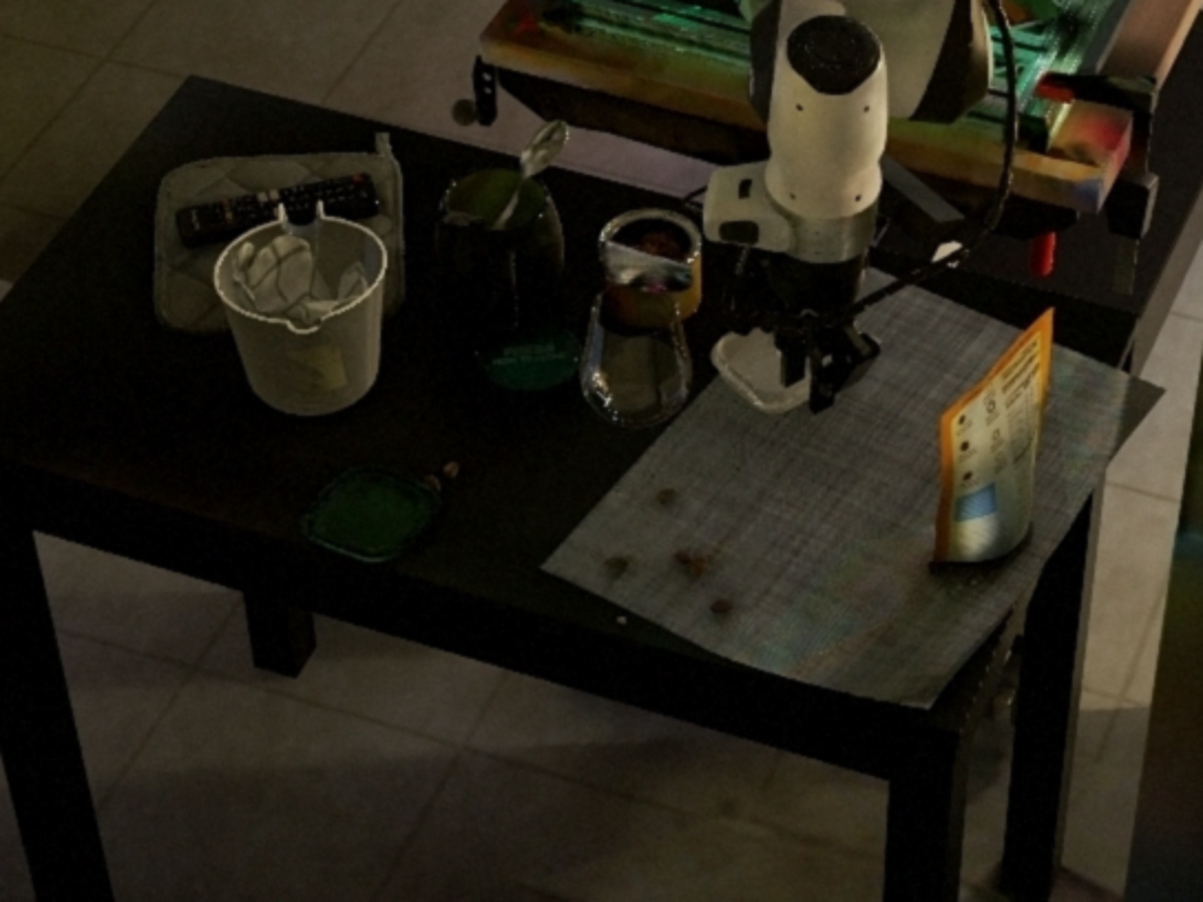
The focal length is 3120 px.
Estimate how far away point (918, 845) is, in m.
2.43
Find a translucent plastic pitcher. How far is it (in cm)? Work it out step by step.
Position in the image: (293, 381)
Endpoints: (300, 228), (300, 415)
Span in pixels = 415 - 228 = 187 px
True span ~ 15.4 cm
Depth = focal length * true span / span in pixels = 3120 * 15.4 / 187 = 256.9 cm
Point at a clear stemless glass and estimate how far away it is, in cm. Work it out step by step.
Position in the image: (624, 387)
Endpoints: (635, 281), (635, 426)
Span in pixels = 426 - 281 = 145 px
True span ~ 11.7 cm
Depth = focal length * true span / span in pixels = 3120 * 11.7 / 145 = 251.8 cm
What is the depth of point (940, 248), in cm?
352.8
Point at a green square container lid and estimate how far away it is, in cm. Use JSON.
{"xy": [370, 531], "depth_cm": 243.5}
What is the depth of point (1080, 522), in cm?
274.8
